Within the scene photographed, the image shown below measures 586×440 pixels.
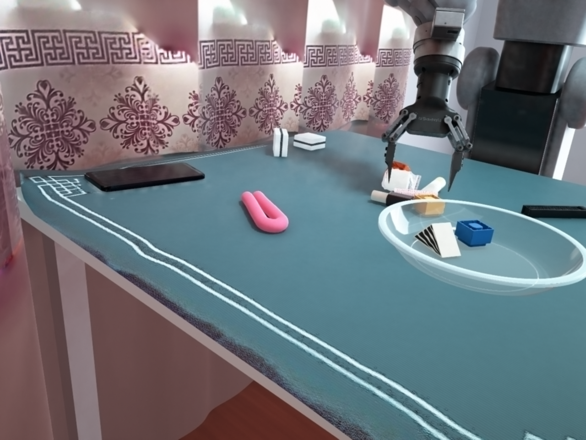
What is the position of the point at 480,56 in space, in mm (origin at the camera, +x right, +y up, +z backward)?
(411, 357, -1027)

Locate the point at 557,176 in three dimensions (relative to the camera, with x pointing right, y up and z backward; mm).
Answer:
(597, 98, -1059)

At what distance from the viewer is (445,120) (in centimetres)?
70.6

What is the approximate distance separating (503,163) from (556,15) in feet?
1.023

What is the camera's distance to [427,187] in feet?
2.511

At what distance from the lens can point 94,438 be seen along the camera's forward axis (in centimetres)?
83.0

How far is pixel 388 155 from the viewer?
0.726 meters

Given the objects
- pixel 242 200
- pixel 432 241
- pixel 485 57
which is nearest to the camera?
pixel 432 241

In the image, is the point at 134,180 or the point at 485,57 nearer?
the point at 134,180

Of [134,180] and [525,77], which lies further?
[525,77]

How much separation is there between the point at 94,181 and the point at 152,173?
0.290ft

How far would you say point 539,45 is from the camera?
3.069 feet

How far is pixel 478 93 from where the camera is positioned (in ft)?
3.419

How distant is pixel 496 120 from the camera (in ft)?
3.383

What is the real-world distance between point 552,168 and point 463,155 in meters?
0.193

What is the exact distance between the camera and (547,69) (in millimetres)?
943

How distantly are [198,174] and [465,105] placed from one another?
66.6 centimetres
